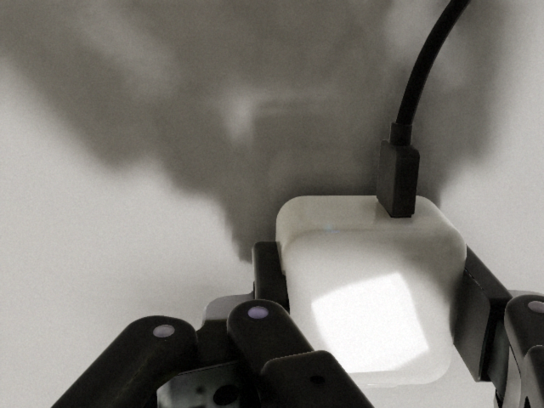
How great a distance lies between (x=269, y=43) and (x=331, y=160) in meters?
0.036

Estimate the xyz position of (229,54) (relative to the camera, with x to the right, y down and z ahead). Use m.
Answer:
(-0.011, -0.039, 0.155)

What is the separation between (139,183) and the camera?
16.6 centimetres

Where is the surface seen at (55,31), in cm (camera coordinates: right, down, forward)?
(-5.5, -4.4, 15.0)

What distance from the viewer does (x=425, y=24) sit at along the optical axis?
0.155 m

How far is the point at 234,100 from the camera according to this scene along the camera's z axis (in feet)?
0.522

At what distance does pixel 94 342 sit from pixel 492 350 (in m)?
0.117

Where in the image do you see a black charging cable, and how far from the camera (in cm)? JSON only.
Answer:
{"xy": [410, 99], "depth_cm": 13.9}

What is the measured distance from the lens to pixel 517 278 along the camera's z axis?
0.603 feet

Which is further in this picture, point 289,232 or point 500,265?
point 500,265

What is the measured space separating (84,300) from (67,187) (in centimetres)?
3.6

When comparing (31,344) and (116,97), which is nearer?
(116,97)

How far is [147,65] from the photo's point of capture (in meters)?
0.155

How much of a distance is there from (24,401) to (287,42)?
0.457 feet

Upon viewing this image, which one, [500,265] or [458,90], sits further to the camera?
[500,265]

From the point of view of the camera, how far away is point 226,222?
0.563ft

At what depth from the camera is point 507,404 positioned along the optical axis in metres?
0.120

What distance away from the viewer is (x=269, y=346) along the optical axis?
107 mm
